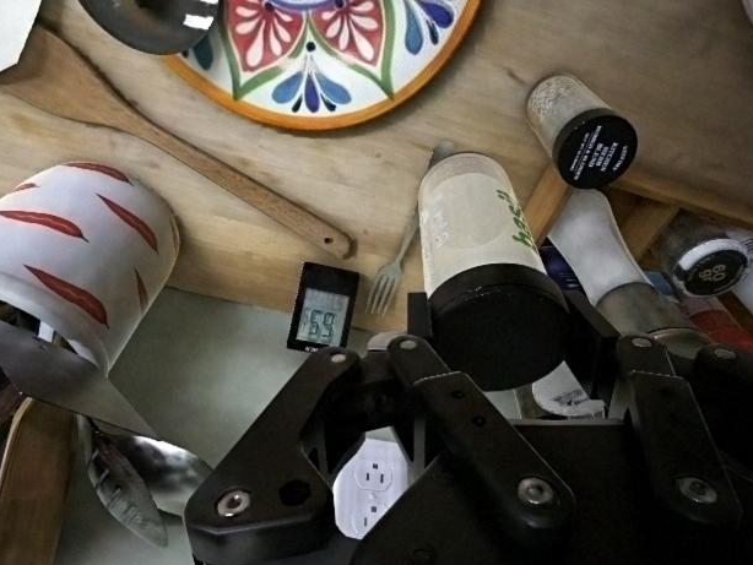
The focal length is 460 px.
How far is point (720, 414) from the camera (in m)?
0.117
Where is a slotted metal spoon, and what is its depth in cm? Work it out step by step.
Position in the image: (99, 450)
Opposite edges: (82, 430), (161, 549)
Apparent size = sqrt((161 - 82)^2 + (549 - 430)^2) = 143 px
True size: about 9.5 cm
Depth = focal length * true size / apparent size = 460 * 9.5 / 143 = 30.6 cm
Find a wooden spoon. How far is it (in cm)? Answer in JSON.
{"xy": [59, 80], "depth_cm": 35.9}
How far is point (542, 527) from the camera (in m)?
0.066
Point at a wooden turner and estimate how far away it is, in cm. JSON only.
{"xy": [26, 526], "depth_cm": 25.1}
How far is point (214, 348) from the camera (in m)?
0.464
